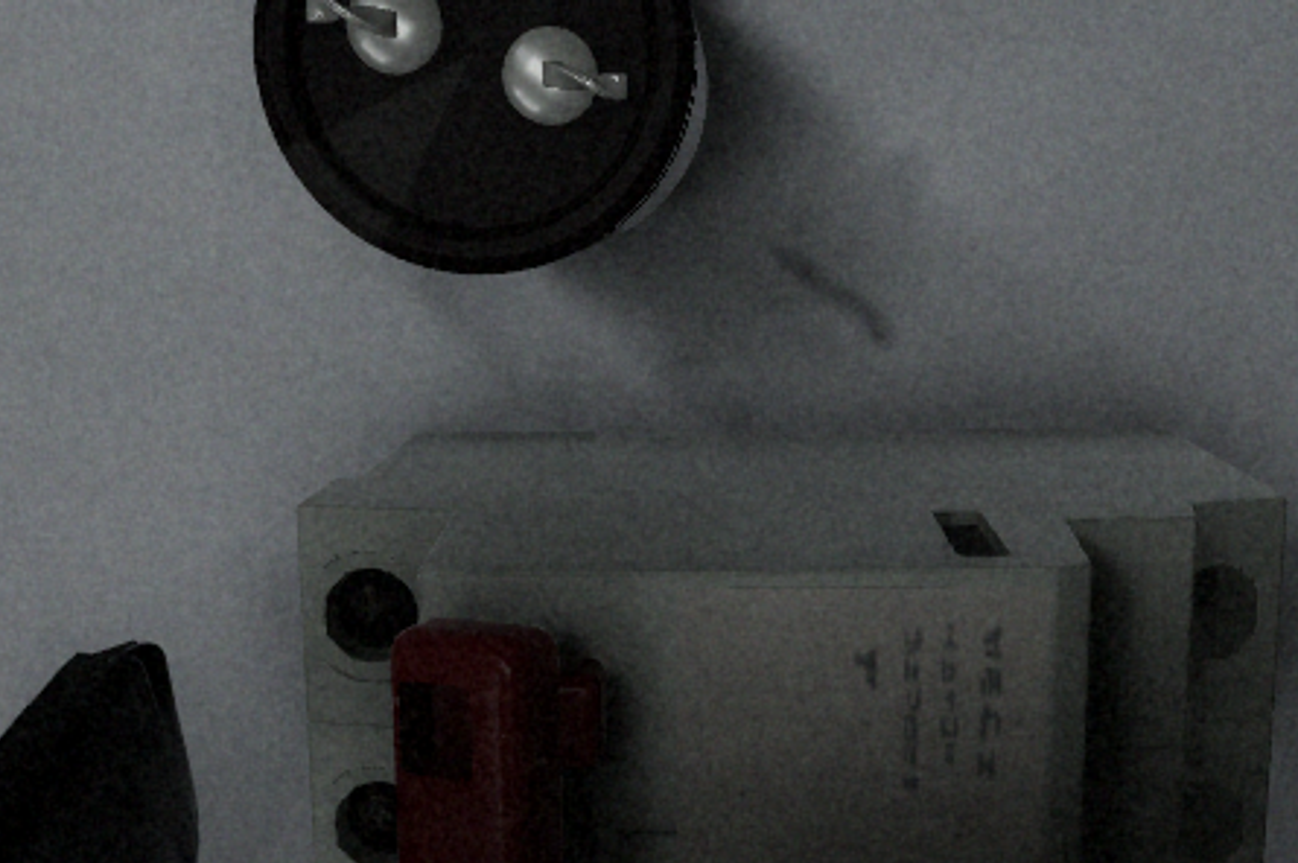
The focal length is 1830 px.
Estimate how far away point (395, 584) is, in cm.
13.7
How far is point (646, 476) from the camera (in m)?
0.144
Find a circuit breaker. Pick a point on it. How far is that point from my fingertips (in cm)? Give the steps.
Where the fingertips would meet: at (811, 714), depth: about 14.5 cm
Circuit breaker: at (625, 692), depth: about 11.1 cm
Ahead = object depth - fingertip depth = 11.1 - 14.5 = -3.4 cm
Right of the fingertips: about -1.3 cm
Down from the fingertips: about -0.4 cm
Straight-line distance = sqrt(ahead^2 + right^2 + down^2) = sqrt((-3.4)^2 + (-1.3)^2 + (-0.4)^2) = 3.7 cm
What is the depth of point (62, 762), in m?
0.123
